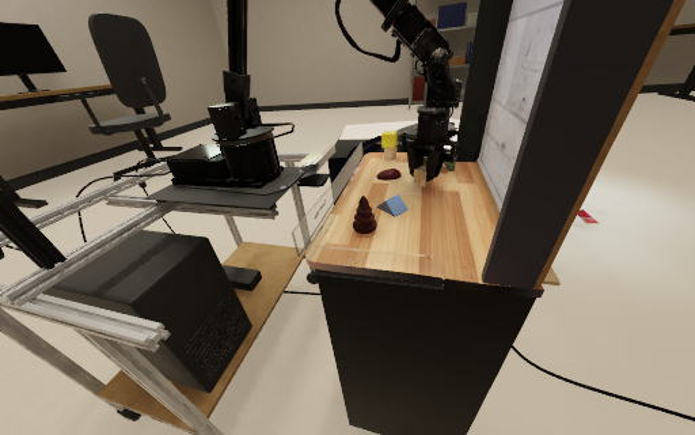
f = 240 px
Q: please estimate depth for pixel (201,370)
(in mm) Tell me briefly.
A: Roughly 486 mm from the viewpoint.
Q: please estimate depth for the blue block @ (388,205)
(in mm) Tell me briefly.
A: Roughly 361 mm from the viewpoint.
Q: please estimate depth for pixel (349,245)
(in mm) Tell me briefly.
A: Roughly 315 mm from the viewpoint.
